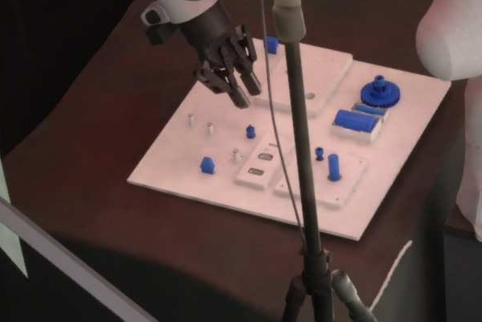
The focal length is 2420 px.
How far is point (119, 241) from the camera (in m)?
3.615
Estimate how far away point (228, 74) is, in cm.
366.9
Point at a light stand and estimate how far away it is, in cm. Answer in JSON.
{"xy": [288, 27], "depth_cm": 305.9}
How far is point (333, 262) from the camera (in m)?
3.559
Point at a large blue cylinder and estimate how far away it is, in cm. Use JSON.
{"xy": [343, 117], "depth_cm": 373.2}
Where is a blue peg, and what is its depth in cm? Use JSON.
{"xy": [333, 175], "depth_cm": 364.9}
